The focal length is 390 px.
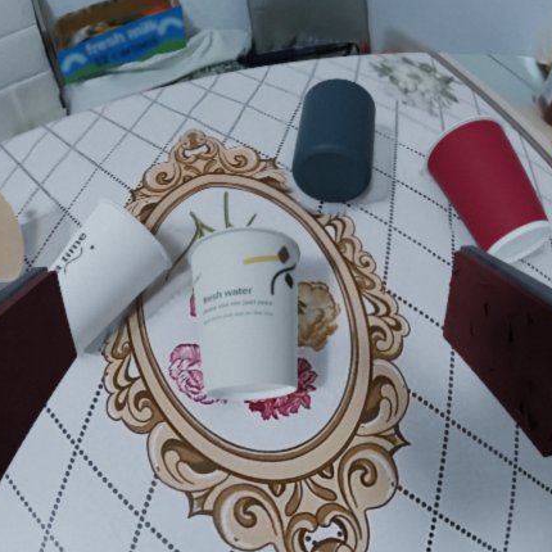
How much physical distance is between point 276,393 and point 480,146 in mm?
244

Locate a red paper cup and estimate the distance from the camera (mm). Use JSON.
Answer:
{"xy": [478, 177], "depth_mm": 271}

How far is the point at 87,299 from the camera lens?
22.0cm

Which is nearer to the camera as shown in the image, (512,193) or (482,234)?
(512,193)

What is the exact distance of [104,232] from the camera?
227 millimetres

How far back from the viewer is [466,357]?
7.3cm

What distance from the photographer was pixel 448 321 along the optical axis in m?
0.082

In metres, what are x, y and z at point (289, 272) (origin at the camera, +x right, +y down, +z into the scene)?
(0.008, -0.002, 0.227)

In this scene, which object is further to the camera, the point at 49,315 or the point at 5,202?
the point at 5,202

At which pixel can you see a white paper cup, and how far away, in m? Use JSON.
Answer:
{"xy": [266, 261], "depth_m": 0.217}

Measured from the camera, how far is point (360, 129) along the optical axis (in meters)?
0.293

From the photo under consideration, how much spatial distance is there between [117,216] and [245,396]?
14.0 centimetres

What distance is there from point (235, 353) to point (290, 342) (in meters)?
0.033

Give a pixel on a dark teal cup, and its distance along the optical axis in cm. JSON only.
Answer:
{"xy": [335, 135], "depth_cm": 28.1}

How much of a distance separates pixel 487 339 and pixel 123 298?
222 mm

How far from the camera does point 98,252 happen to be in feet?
0.733

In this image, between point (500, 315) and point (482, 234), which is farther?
point (482, 234)

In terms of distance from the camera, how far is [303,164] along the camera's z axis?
0.295 metres

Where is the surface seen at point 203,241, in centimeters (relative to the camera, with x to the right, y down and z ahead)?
(-4.3, -2.0, 22.7)

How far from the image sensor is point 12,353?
0.054m
